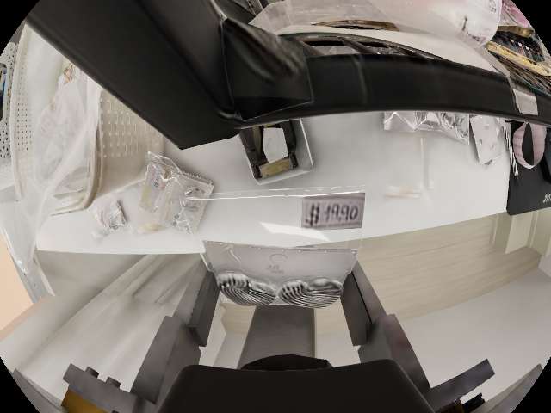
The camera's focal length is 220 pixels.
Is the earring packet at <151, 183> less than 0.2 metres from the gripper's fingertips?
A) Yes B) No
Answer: A) Yes
